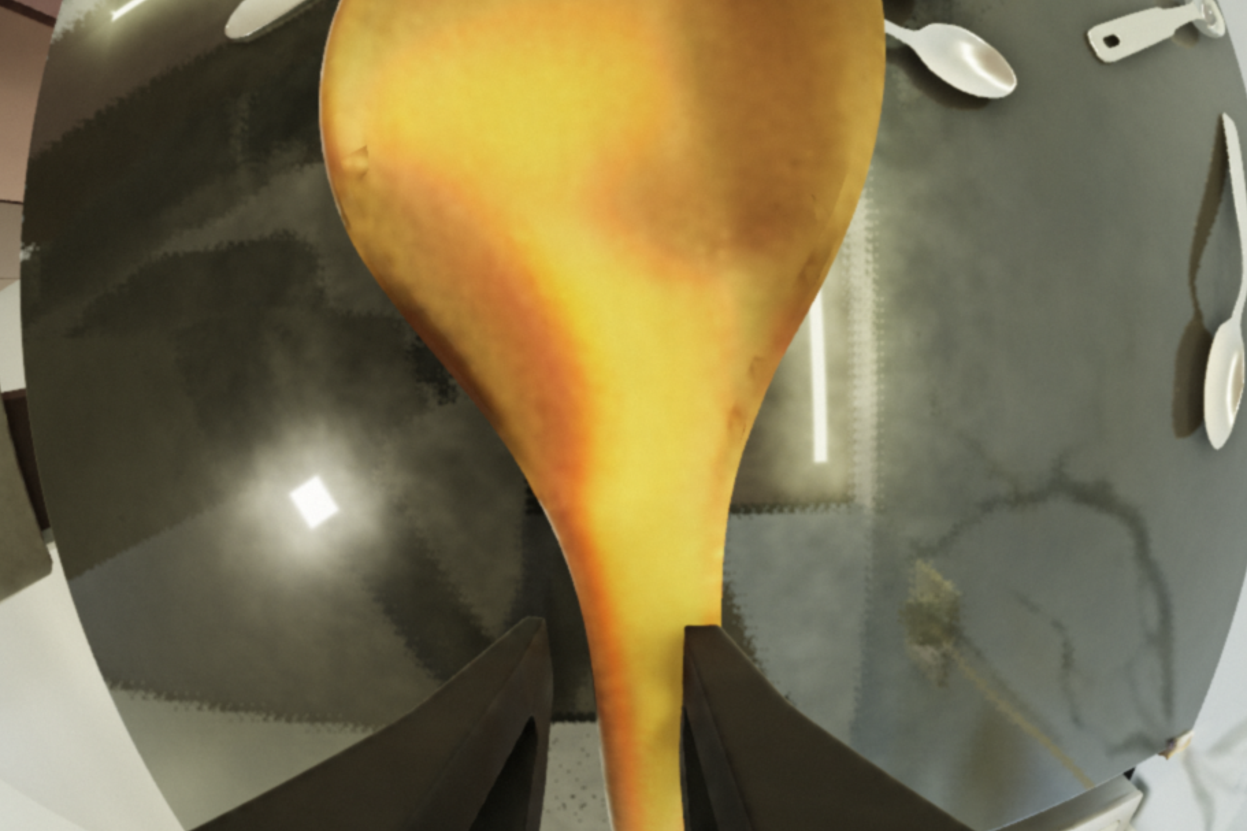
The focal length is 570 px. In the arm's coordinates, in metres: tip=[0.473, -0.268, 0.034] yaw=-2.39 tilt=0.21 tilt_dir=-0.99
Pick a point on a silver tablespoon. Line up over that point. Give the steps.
Silver tablespoon: pixel (1223, 352)
Going straight down, the gripper lands at: (618, 508)
Error right in the picture ≈ 0.242 m
Error up in the picture ≈ 0.058 m
Picture right, in the arm's axes = (cos(yaw), sin(yaw)) = (cos(-2.39), sin(-2.39)) = (-0.731, -0.683)
Picture up, in the arm's axes = (-sin(yaw), cos(yaw)) = (0.683, -0.731)
Move = error right · picture right + error up · picture up = 0.242 · (-0.731, -0.683) + 0.058 · (0.683, -0.731) = (-0.137, -0.208) m
New position = tip + move = (0.473, -0.268) + (-0.137, -0.208) = (0.336, -0.476) m
Distance to move = √((-0.137)² + (-0.208)²) = 0.249 m
Lined up already (within 0.02 m)? 0.249 ≥ 0.02, so no
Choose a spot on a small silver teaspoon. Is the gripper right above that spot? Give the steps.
Small silver teaspoon: pixel (988, 70)
Going straight down, the gripper lands at: (618, 508)
Error right in the picture ≈ 0.111 m
Error up in the picture ≈ 0.135 m
Picture right, in the arm's axes = (cos(yaw), sin(yaw)) = (cos(-2.39), sin(-2.39)) = (-0.731, -0.683)
Picture up, in the arm's axes = (-sin(yaw), cos(yaw)) = (0.683, -0.731)
Move = error right · picture right + error up · picture up = 0.111 · (-0.731, -0.683) + 0.135 · (0.683, -0.731) = (0.011, -0.174) m
New position = tip + move = (0.473, -0.268) + (0.011, -0.174) = (0.484, -0.442) m
Distance to move = √(0.011² + (-0.174)²) = 0.174 m
Lined up (within 0.02 m)? 0.174 ≥ 0.02, so no
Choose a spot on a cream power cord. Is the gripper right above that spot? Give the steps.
Cream power cord: pixel (1128, 828)
Going straight down, the gripper lands at: (618, 508)
Error right in the picture ≈ 0.326 m
Error up in the picture ≈ -0.239 m
Picture right, in the arm's axes = (cos(yaw), sin(yaw)) = (cos(-2.39), sin(-2.39)) = (-0.731, -0.683)
Picture up, in the arm's axes = (-sin(yaw), cos(yaw)) = (0.683, -0.731)
Move = error right · picture right + error up · picture up = 0.326 · (-0.731, -0.683) + (-0.239) · (0.683, -0.731) = (-0.402, -0.048) m
New position = tip + move = (0.473, -0.268) + (-0.402, -0.048) = (0.071, -0.316) m
Distance to move = √((-0.402)² + (-0.048)²) = 0.405 m
Lined up (within 0.02 m)? 0.405 ≥ 0.02, so no
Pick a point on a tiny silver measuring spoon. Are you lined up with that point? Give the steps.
Tiny silver measuring spoon: pixel (1127, 41)
Going straight down, the gripper lands at: (618, 508)
Error right in the picture ≈ 0.189 m
Error up in the picture ≈ 0.175 m
Picture right, in the arm's axes = (cos(yaw), sin(yaw)) = (cos(-2.39), sin(-2.39)) = (-0.731, -0.683)
Picture up, in the arm's axes = (-sin(yaw), cos(yaw)) = (0.683, -0.731)
Move = error right · picture right + error up · picture up = 0.189 · (-0.731, -0.683) + 0.175 · (0.683, -0.731) = (-0.019, -0.257) m
New position = tip + move = (0.473, -0.268) + (-0.019, -0.257) = (0.454, -0.525) m
Distance to move = √((-0.019)² + (-0.257)²) = 0.258 m
Lined up (within 0.02 m)? 0.258 ≥ 0.02, so no
